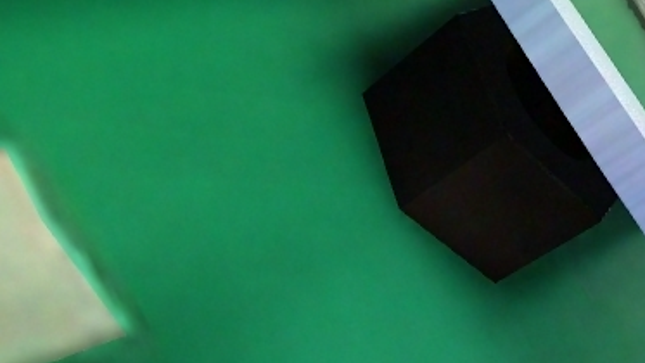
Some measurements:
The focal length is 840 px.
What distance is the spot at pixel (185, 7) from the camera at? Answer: 268 mm, roughly.
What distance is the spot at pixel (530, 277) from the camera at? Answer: 325 mm, roughly.
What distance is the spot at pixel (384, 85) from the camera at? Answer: 302 mm, roughly.
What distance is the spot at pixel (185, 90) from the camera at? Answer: 247 mm, roughly.
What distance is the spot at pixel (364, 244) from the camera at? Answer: 264 mm, roughly.
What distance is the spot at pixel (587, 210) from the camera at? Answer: 273 mm, roughly.
